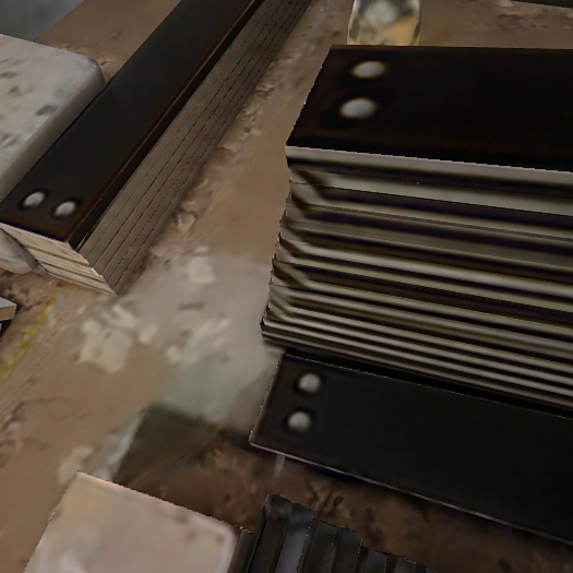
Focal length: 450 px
[request] Give the depth of the stacked strips near 129,255 relative to the camera. Give it in millimetres.
[reply] 412
[request] If I drew a straight line from the spot at 530,163 to the piled strips near 371,218, how long would it be, in millimetres?
[reply] 72
[request] Is the piled strip near 503,129 in front of the single black strip near 432,425, as seen from the camera?
[reply] Yes.
[request] Depth reading at the spot at 221,10, in millimetres?
[reply] 506
[request] Of the spot at 329,339 and the piled strips near 371,218, which lies nearer to the camera?
[reply] piled strips near 371,218
[request] depth from camera for the spot at 466,79
Give it in millimetres.
[reply] 199
[request] Estimate the distance from the camera to the spot at 530,163. Give it in millimetres.
[reply] 164
[request] Measure the straight-line distance from the single black strip near 432,425 to the piled strip near 503,129. Give it in millimetres.
[reply] 200
